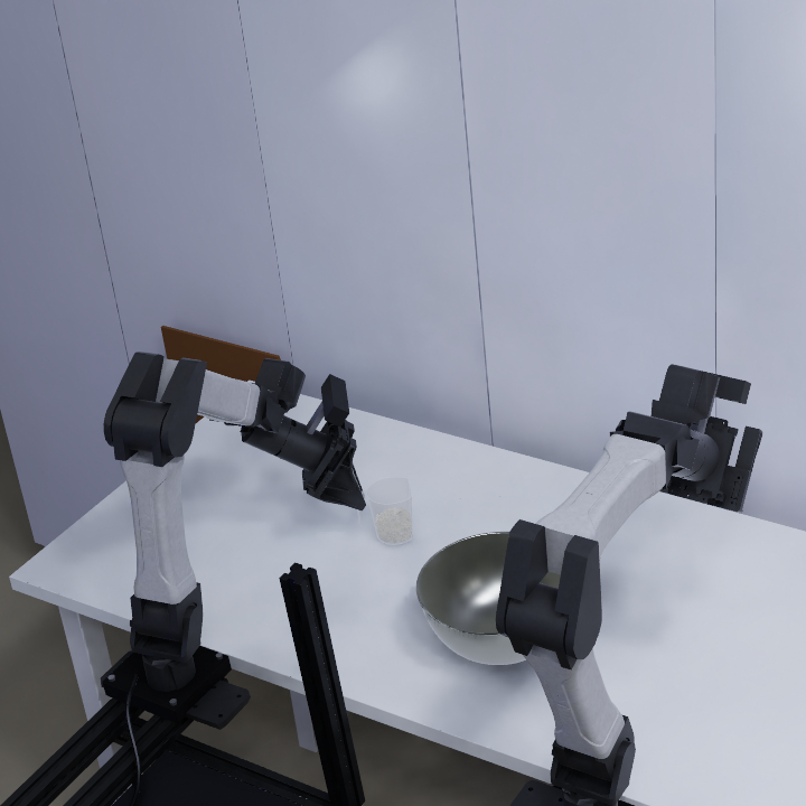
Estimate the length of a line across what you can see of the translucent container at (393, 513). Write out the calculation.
True size ≈ 9.7 cm
Edges: (382, 479), (403, 542)
Size in pixels = √((403 - 382)² + (542 - 479)²) = 66 px
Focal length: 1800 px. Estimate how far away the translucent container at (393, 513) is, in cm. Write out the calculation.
Depth = focal length × true size / size in pixels = 1800 × 9.7 / 66 = 264.5 cm
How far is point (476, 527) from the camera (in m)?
2.61
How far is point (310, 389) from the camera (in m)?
3.05
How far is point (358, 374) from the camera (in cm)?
296.7
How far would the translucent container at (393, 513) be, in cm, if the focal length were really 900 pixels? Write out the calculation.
Depth = focal length × true size / size in pixels = 900 × 9.7 / 66 = 132.3 cm
